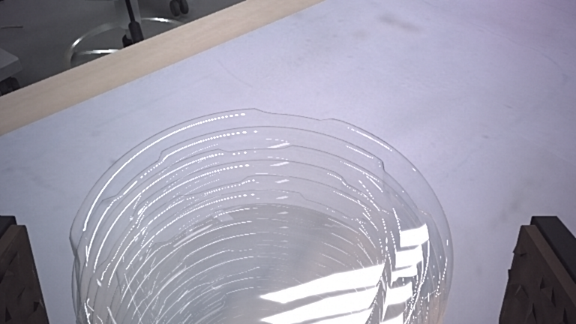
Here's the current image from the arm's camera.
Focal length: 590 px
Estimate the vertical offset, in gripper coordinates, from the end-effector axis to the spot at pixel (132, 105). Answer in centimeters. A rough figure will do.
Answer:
8 cm down
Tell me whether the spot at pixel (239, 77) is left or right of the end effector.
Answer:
left
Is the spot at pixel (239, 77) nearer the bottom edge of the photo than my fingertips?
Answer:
no
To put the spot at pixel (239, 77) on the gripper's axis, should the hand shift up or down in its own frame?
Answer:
down
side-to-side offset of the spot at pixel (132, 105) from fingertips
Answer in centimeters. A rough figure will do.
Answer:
10 cm to the left
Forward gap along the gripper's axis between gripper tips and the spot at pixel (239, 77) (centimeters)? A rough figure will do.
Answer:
32 cm
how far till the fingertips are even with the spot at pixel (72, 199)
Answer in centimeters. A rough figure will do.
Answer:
20 cm
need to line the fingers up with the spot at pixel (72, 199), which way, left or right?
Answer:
left
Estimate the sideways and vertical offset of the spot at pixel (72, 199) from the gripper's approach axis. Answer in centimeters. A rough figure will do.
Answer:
12 cm to the left, 10 cm down
